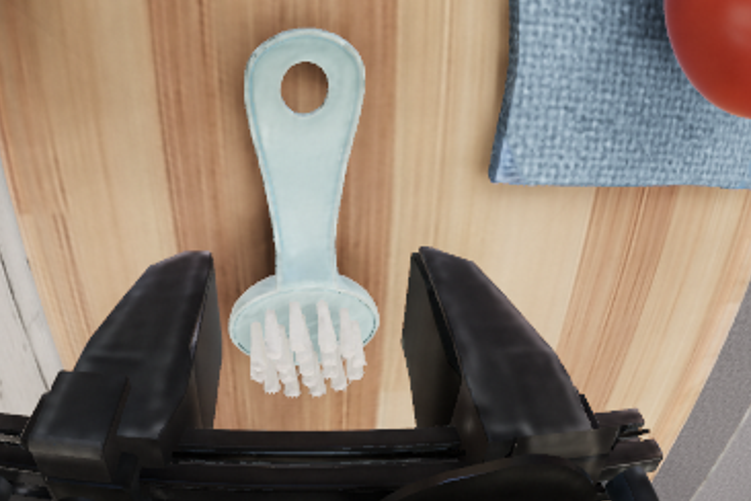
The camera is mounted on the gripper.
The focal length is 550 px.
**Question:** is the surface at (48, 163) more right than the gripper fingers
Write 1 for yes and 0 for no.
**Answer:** 0

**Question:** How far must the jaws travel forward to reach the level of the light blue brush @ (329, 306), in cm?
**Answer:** 2.9 cm

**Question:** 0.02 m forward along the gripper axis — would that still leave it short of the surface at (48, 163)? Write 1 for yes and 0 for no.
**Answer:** 1

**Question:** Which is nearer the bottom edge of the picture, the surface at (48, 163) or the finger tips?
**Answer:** the finger tips

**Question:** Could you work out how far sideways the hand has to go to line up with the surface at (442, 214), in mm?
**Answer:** 37 mm right

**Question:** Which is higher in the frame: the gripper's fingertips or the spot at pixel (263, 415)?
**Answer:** the gripper's fingertips

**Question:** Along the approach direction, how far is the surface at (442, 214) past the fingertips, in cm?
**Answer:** 4.6 cm

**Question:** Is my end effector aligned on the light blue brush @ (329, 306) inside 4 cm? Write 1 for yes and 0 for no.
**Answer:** 1

